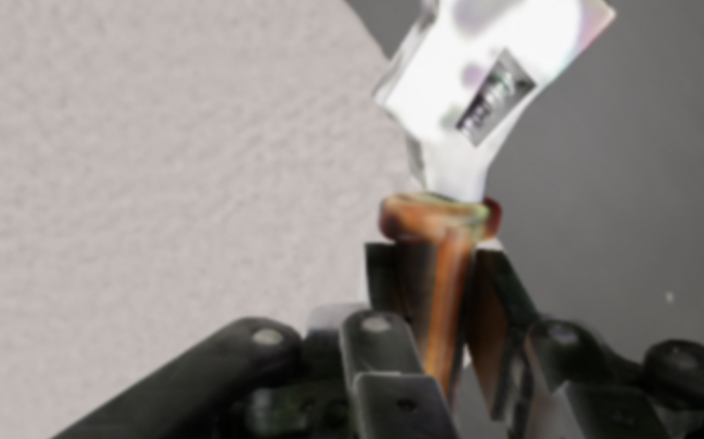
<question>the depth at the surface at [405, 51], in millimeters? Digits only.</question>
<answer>158</answer>
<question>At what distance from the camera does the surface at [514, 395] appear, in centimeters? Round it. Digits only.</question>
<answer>14</answer>
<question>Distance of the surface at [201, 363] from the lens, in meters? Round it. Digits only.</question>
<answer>0.11</answer>
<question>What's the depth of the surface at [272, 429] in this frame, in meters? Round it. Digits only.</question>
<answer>0.12</answer>
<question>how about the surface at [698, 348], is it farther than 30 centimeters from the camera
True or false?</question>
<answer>False.</answer>
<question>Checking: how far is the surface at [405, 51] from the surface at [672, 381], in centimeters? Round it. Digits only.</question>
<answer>8</answer>
